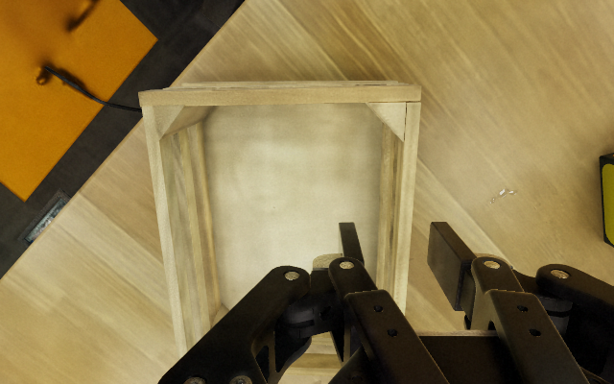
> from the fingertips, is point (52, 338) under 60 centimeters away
yes
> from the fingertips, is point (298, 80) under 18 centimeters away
yes
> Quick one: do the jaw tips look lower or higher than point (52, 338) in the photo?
higher
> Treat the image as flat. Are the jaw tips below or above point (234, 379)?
above
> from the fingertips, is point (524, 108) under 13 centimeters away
yes
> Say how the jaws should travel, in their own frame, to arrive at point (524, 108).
right by 7.5 centimeters / up by 5.5 centimeters / forward by 4.6 centimeters
